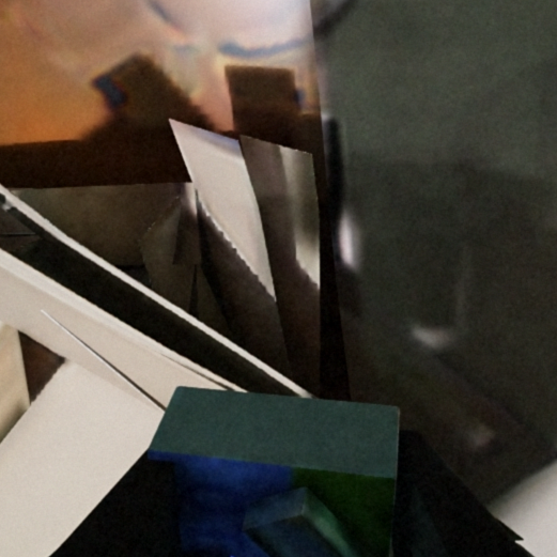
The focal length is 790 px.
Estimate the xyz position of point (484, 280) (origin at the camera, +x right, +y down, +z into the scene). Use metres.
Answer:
(0.067, 0.001, 0.255)

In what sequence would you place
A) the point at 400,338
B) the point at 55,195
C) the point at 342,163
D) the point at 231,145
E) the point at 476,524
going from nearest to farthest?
the point at 476,524
the point at 231,145
the point at 55,195
the point at 342,163
the point at 400,338

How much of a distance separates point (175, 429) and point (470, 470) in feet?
0.726

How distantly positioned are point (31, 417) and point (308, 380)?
0.301ft

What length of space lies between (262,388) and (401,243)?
2.69 inches

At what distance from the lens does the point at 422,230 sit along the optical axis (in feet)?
0.818

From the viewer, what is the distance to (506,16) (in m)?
0.212

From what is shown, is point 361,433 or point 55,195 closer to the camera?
point 361,433

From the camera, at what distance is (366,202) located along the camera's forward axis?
0.247 meters

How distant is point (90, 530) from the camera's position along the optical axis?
0.079 metres

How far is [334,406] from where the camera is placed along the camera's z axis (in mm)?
102

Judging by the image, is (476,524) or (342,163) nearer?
(476,524)

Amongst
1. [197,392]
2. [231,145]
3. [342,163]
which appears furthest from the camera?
[342,163]

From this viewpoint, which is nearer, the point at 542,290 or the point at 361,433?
the point at 361,433

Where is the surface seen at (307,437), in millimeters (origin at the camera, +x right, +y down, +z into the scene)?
(3, 19, 96)

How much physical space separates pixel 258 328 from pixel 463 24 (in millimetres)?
104

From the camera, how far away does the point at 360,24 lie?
0.220 m

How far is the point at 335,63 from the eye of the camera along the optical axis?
0.226 meters

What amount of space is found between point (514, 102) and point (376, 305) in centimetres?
8.1

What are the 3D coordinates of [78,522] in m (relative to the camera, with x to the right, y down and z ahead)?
(-0.058, 0.071, 0.234)

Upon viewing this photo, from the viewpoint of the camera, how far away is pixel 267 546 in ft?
0.305

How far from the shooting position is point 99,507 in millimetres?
84
